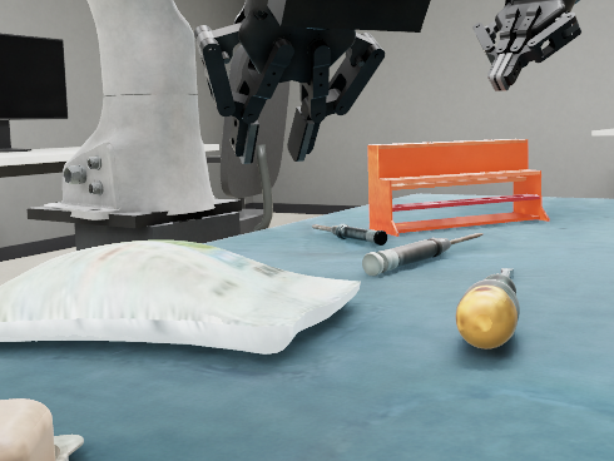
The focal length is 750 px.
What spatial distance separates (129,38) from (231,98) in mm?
402

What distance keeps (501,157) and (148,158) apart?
1.315 feet

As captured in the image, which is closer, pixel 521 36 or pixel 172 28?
pixel 521 36

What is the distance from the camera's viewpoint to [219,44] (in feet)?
1.620

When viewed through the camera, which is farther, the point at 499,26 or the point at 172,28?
the point at 172,28

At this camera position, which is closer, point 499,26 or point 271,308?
point 271,308

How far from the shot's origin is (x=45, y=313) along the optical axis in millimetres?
386

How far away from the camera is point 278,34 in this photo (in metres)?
0.495

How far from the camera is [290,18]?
413 mm

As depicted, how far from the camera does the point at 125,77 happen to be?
87.7cm

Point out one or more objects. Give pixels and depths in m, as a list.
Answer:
- orange rack (411, 173): 0.742 m
- small black screwdriver (343, 234): 0.695 m
- white snack bag (142, 284): 0.381 m

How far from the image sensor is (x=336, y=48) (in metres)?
0.518

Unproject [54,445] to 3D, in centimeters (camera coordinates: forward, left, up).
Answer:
(25.8, 8.2, -7.0)

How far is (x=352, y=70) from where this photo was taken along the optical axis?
54.3 centimetres

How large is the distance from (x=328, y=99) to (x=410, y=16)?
128 mm

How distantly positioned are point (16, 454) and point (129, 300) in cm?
16.0

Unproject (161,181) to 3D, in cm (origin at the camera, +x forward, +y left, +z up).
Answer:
(88.7, 16.8, 5.8)

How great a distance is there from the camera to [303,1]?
1.342 feet
